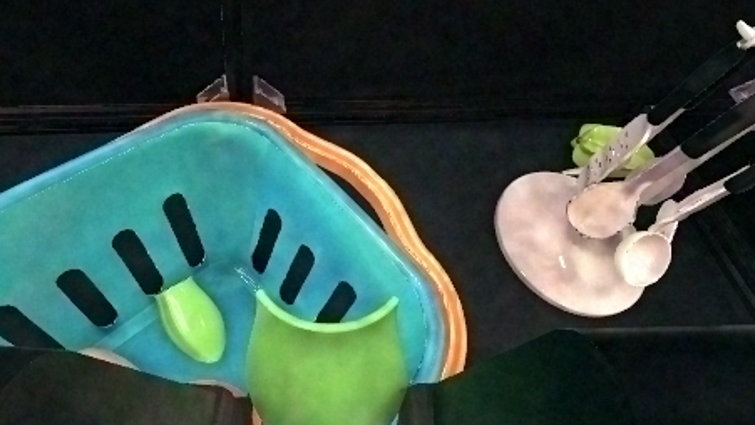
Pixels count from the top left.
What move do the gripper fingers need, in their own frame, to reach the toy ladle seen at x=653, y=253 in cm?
23.4 centimetres to the right, 3.4 centimetres up, 20.7 centimetres forward
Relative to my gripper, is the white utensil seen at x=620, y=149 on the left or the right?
Right
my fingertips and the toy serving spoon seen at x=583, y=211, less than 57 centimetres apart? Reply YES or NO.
YES
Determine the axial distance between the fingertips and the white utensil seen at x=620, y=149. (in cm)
About 17.4 centimetres
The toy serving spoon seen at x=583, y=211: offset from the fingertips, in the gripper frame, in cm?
18.4 centimetres to the right, 6.5 centimetres up, 20.7 centimetres forward
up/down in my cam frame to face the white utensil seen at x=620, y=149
Up
